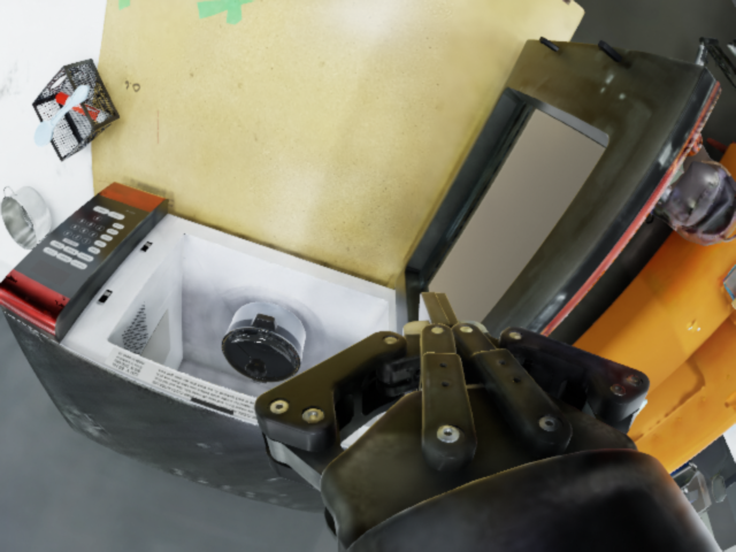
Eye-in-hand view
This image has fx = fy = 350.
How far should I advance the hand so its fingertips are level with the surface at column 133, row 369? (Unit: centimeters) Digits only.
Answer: 6.6
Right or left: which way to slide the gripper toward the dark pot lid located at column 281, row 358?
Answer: left
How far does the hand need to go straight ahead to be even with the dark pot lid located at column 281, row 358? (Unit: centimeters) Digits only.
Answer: 24.8
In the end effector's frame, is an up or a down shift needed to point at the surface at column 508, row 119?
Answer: up
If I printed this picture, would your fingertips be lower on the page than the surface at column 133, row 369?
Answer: no
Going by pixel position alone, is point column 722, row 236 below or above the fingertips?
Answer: above
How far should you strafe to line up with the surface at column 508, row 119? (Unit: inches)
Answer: 5.0 right
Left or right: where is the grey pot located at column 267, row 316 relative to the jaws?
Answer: left
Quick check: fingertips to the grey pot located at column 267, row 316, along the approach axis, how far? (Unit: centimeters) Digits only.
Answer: 25.2
